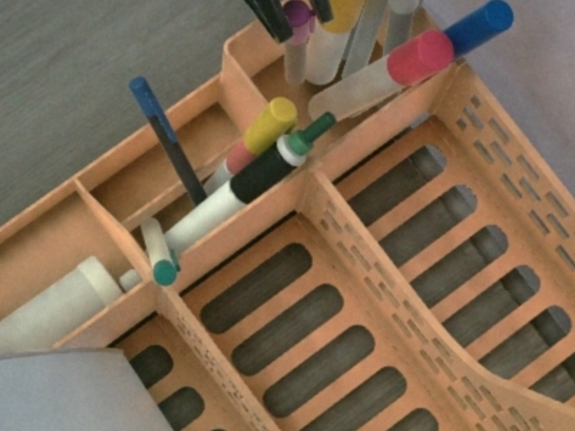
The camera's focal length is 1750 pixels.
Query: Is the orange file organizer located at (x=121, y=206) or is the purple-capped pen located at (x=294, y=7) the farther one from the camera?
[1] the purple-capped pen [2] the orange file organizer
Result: 2
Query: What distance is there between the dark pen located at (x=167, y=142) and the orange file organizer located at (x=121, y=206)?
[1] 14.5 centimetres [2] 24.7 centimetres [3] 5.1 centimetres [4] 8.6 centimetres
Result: 4
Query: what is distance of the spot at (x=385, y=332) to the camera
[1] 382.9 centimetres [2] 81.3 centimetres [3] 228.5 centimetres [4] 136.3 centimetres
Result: 2
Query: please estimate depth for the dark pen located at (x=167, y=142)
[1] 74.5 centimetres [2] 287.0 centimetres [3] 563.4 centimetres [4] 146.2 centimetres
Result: 1
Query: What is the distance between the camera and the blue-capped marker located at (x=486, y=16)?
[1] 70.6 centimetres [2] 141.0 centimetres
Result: 1
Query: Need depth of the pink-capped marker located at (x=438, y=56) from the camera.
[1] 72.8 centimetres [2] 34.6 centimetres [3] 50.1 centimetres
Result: 1
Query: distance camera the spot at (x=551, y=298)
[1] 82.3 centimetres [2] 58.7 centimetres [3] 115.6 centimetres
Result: 1
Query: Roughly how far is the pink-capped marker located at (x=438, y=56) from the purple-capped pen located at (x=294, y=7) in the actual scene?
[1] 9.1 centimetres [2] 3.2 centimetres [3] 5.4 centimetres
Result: 1
